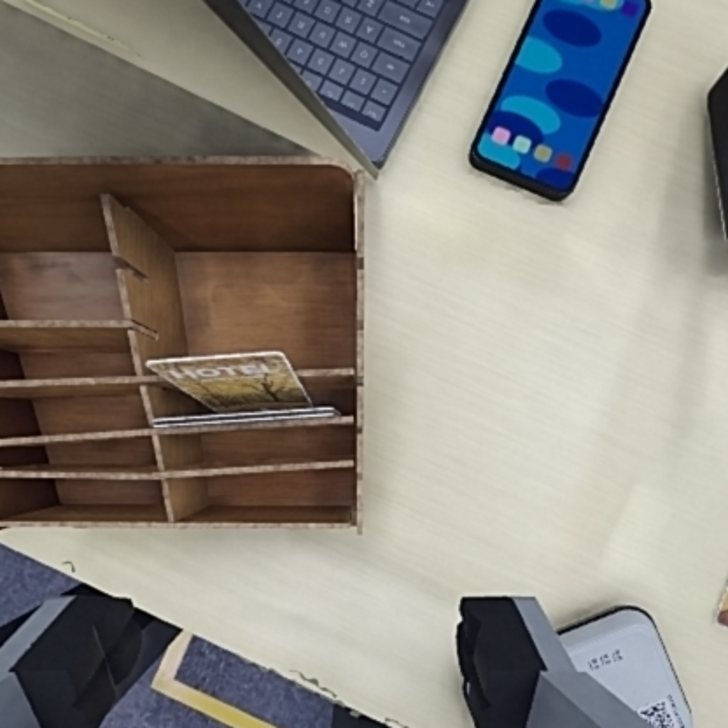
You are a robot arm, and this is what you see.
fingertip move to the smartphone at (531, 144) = right: 0.14 meters / up: 0.16 meters / forward: 0.26 meters
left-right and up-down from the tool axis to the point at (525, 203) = right: 0.14 meters / up: 0.12 meters
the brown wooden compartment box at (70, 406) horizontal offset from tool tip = left: 0.16 meters
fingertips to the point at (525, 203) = 0.31 meters
